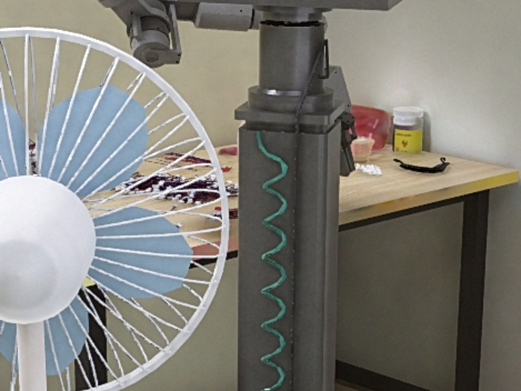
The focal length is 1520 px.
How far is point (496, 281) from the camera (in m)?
3.483
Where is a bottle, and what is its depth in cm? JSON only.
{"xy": [412, 136], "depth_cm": 349.7}
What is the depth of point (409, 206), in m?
3.112
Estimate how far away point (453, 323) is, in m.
3.593
